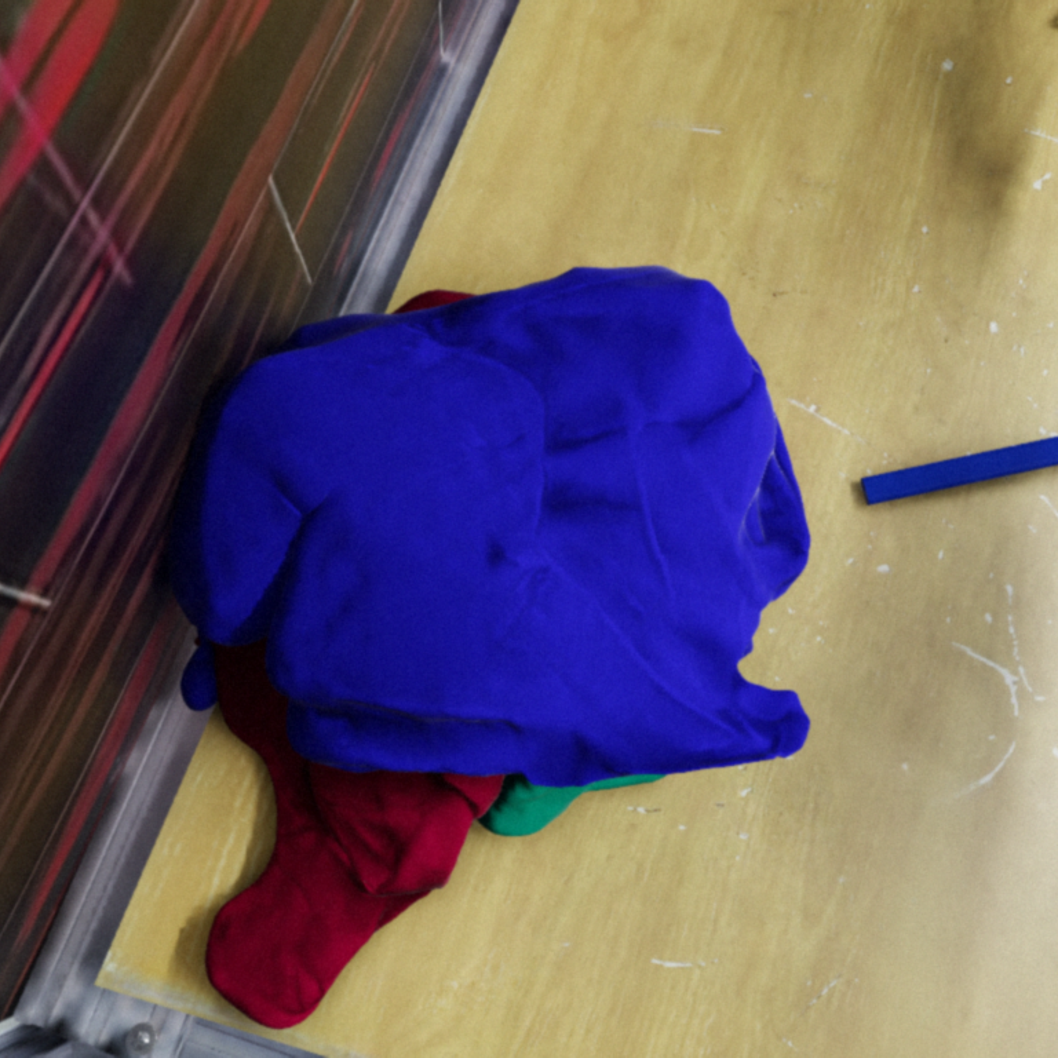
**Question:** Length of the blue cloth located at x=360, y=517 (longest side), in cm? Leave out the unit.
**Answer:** 33.7

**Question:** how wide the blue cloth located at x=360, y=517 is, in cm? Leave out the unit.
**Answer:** 23.7

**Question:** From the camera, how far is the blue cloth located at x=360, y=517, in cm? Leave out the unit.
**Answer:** 45.2

